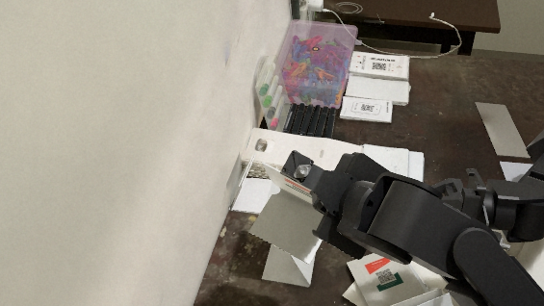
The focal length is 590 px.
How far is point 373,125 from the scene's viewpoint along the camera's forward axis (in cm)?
143.5

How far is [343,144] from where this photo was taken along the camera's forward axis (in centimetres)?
132.2

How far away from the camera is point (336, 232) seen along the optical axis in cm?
63.1

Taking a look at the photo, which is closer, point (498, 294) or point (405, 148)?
point (498, 294)

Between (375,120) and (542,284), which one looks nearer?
(542,284)

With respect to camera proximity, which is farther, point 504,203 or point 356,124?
point 356,124

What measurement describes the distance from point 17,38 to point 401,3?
157.9cm

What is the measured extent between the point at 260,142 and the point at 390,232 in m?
0.82

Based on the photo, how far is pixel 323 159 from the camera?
128.0 cm

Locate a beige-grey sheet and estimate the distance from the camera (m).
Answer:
[505, 137], 1.385 m

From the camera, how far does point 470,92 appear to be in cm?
152.8

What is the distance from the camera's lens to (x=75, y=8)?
0.56m

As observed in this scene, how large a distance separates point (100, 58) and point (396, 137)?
0.91 m

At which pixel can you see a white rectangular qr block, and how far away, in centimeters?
(375, 109), 146.8 centimeters

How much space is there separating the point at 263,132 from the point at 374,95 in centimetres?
33.1

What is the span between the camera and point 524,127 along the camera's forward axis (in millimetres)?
1416

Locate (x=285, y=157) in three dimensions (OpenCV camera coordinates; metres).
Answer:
(0.029, 0.009, 1.289)

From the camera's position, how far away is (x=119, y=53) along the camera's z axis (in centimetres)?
66.6

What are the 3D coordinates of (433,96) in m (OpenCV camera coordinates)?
(0.415, -0.145, 1.519)
